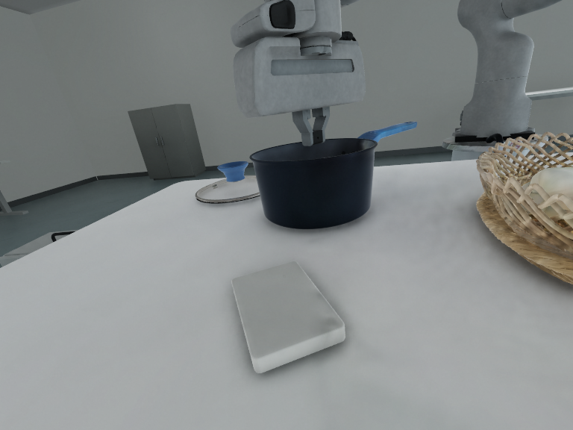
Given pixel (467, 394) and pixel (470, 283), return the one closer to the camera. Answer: Pixel (467, 394) is nearer.
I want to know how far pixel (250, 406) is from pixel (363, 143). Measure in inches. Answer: I get 13.2 inches.
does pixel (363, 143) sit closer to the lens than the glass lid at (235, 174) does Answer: yep
